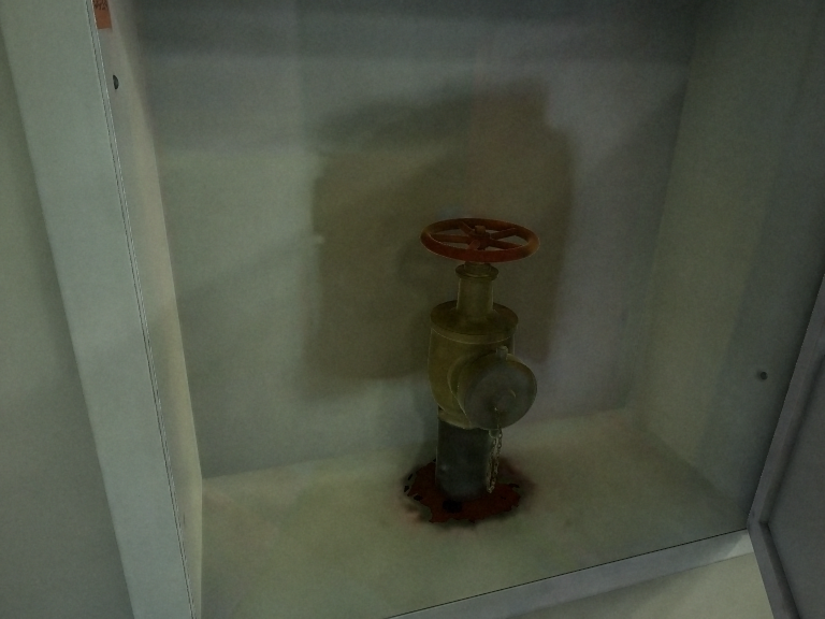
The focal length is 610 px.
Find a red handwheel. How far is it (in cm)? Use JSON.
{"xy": [530, 236], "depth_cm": 67.6}
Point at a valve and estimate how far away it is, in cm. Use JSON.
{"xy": [463, 380], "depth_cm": 66.1}
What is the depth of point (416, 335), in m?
0.83
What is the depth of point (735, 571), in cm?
80.0
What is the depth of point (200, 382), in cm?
76.2
